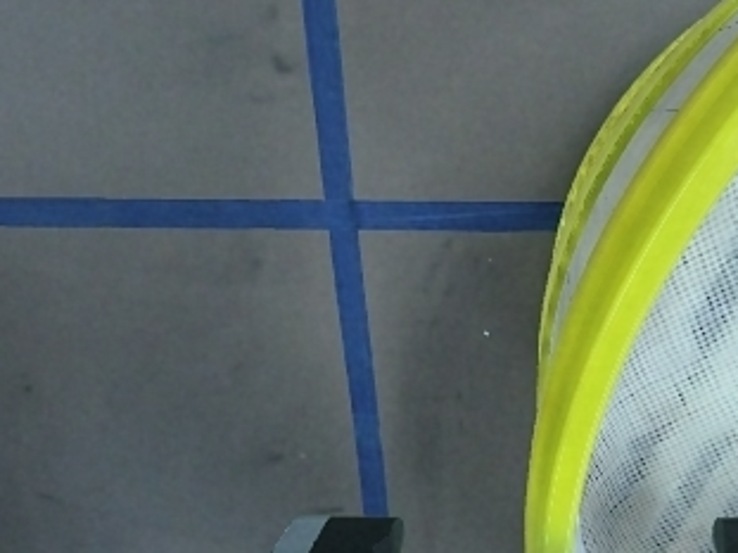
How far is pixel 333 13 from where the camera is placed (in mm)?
185

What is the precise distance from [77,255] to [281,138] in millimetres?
86

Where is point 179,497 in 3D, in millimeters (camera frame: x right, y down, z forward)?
(-64, 90, 259)

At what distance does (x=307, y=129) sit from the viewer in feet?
0.651

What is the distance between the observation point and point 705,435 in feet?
0.312

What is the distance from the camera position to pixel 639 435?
10.0cm

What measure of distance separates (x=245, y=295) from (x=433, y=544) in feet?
0.404

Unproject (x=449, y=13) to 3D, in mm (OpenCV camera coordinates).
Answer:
(29, -80, 173)

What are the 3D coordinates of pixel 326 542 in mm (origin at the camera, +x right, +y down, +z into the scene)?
(-3, 36, 78)

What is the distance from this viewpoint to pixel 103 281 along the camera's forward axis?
0.239 m

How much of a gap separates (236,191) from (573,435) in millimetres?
169

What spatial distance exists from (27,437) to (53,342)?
0.147ft

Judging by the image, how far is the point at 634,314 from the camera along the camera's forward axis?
0.056 meters

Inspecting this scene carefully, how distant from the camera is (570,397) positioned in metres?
0.063

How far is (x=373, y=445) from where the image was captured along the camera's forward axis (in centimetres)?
22.4

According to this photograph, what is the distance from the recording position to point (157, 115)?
0.214m
